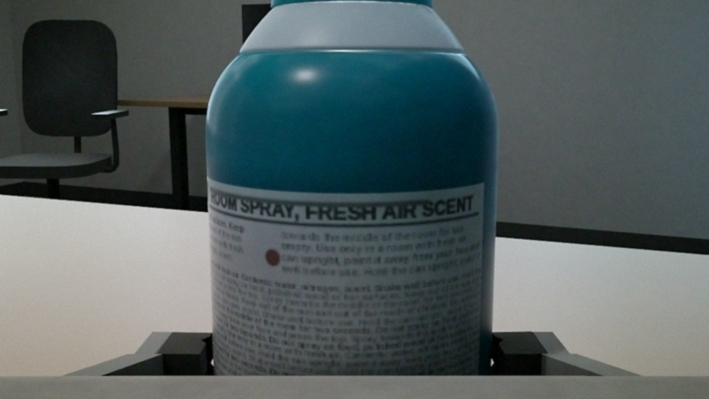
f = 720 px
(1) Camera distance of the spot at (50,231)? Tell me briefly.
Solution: 688 mm.
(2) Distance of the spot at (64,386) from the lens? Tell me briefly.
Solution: 118 mm or so.
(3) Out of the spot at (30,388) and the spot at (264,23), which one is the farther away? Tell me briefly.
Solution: Probably the spot at (264,23).
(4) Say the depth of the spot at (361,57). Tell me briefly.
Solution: It's 135 mm away.
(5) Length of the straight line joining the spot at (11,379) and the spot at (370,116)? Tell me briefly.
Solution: Estimated: 77 mm.
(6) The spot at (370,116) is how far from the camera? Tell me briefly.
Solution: Looks like 131 mm.
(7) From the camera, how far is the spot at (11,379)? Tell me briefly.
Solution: That's 122 mm.
